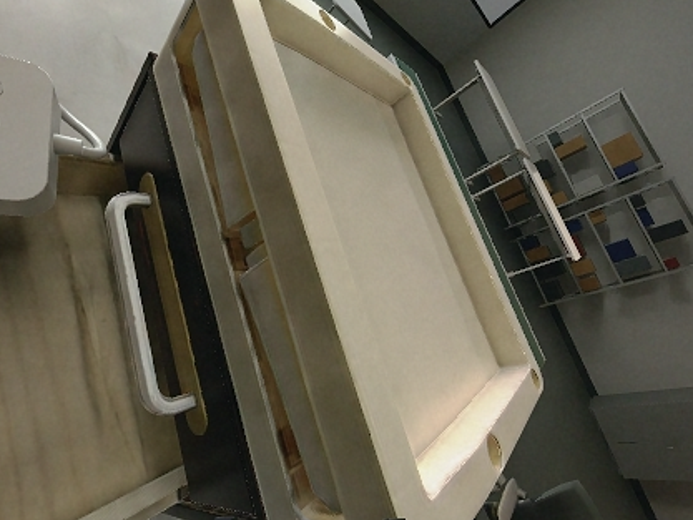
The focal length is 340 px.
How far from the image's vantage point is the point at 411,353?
22.7 cm

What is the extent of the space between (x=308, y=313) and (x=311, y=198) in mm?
56

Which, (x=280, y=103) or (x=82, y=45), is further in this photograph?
(x=82, y=45)

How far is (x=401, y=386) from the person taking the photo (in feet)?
0.67

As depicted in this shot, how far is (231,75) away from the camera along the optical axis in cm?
18.3

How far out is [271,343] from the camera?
19.5 centimetres

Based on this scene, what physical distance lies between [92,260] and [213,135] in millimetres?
233

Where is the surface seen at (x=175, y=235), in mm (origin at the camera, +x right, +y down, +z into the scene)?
(-130, -19, 246)

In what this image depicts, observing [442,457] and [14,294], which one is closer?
[442,457]

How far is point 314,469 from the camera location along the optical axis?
178 mm

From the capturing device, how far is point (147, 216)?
0.904 ft

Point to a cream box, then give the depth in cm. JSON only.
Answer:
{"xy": [358, 281], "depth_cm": 21.3}

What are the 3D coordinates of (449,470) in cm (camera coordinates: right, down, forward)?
(5.1, 10.6, 17.0)

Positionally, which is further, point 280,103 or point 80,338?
point 80,338

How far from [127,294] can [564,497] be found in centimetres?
131.8

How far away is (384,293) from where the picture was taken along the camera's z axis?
0.23m

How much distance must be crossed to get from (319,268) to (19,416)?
0.31 metres

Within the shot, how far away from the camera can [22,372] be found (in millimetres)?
269
